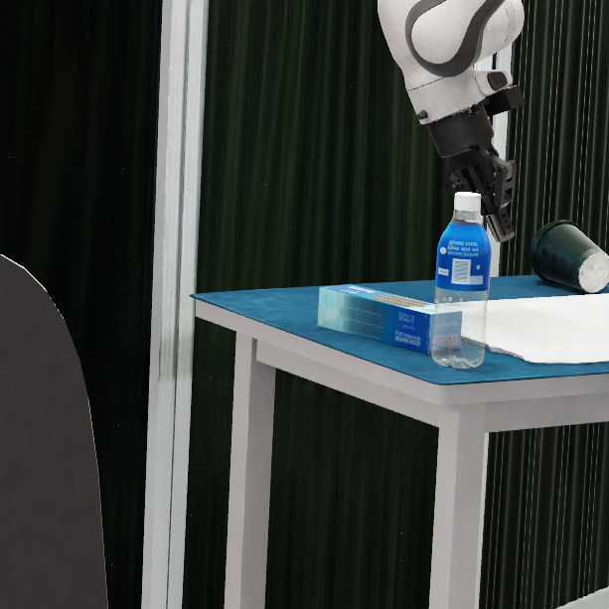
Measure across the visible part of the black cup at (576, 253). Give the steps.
Real size ≈ 7.4 cm
Endpoints: (567, 285), (583, 234)
Size in pixels = √((583 - 567)² + (285 - 234)²) = 53 px
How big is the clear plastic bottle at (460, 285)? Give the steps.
Real size ≈ 18.5 cm
Endpoints: (454, 368), (466, 210)
Size in pixels = √((466 - 454)² + (368 - 210)²) = 158 px
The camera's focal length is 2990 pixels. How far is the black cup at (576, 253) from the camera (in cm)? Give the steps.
Depth = focal length · real size / size in pixels = 2990 · 7.4 / 53 = 417.5 cm
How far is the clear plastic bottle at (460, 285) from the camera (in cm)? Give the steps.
Depth = focal length · real size / size in pixels = 2990 · 18.5 / 158 = 350.1 cm
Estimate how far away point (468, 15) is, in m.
3.580
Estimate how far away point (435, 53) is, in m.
3.600
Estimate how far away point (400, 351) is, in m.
3.600
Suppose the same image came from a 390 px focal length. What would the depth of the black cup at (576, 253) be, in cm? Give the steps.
Depth = focal length · real size / size in pixels = 390 · 7.4 / 53 = 54.5 cm
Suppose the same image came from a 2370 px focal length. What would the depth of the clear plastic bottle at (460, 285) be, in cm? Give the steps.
Depth = focal length · real size / size in pixels = 2370 · 18.5 / 158 = 277.5 cm
